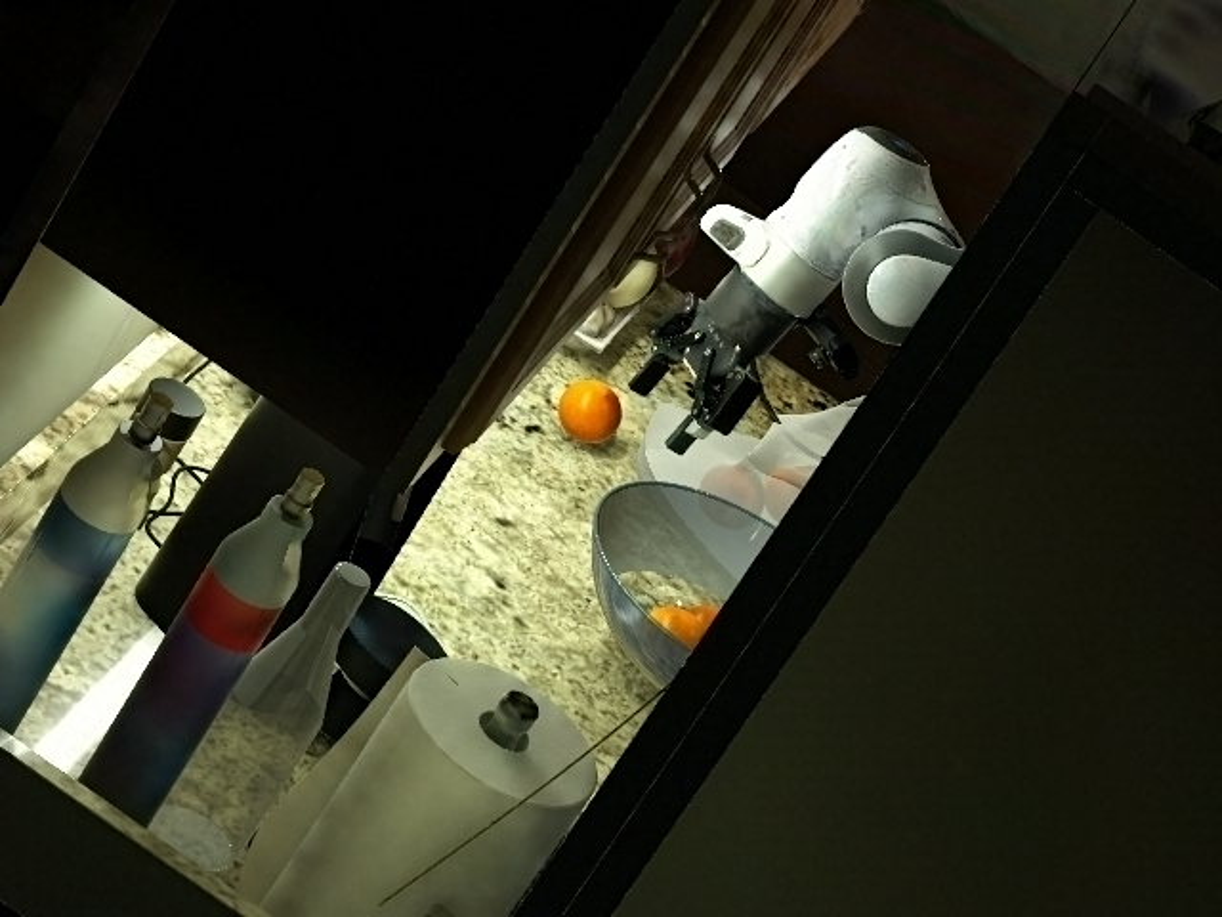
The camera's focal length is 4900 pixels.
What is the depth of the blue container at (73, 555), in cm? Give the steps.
Physical span ≈ 6.5 cm
Edge pixels: (32, 531), (108, 576)
Apparent span = sqrt((108 - 32)^2 + (576 - 531)^2) = 88 px
Depth = focal length * physical span / apparent span = 4900 * 6.5 / 88 = 361.9 cm
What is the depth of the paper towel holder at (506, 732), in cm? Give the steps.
Physical span ≈ 4.2 cm
Edge pixels: (495, 743), (527, 695)
Apparent span = sqrt((527 - 495)^2 + (743 - 695)^2) = 58 px
Depth = focal length * physical span / apparent span = 4900 * 4.2 / 58 = 354.8 cm
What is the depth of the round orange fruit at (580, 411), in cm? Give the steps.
Physical span ≈ 6.1 cm
Edge pixels: (557, 411), (621, 411)
Apparent span = 621 - 557 = 64 px
Depth = focal length * physical span / apparent span = 4900 * 6.1 / 64 = 467.0 cm
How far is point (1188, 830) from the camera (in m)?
3.238
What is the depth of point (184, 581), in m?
3.997
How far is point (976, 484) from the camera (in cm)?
319.4
